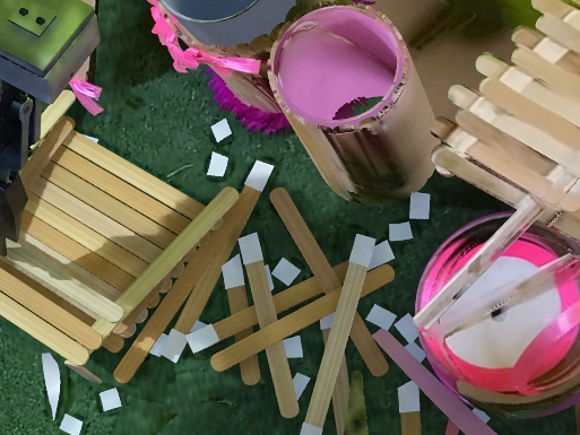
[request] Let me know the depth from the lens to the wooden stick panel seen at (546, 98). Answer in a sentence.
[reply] The camera depth at the wooden stick panel seen at (546, 98) is 36.3 inches.
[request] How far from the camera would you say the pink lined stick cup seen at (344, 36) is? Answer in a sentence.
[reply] The distance between the lens and the pink lined stick cup seen at (344, 36) is 37.8 inches.
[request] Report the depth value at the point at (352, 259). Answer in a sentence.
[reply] Looking through the camera, the point at (352, 259) is about 39.5 inches away.
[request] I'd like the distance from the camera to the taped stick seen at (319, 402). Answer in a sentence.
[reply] From where the picture was taken, the taped stick seen at (319, 402) is about 39.0 inches away.
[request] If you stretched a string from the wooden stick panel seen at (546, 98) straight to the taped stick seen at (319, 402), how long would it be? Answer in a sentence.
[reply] In the real scene, the wooden stick panel seen at (546, 98) and the taped stick seen at (319, 402) are separated by 7.7 inches, point to point.
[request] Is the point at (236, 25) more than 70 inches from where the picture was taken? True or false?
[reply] False
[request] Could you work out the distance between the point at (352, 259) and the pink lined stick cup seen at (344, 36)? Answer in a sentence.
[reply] The point at (352, 259) and the pink lined stick cup seen at (344, 36) are 4.6 inches apart.
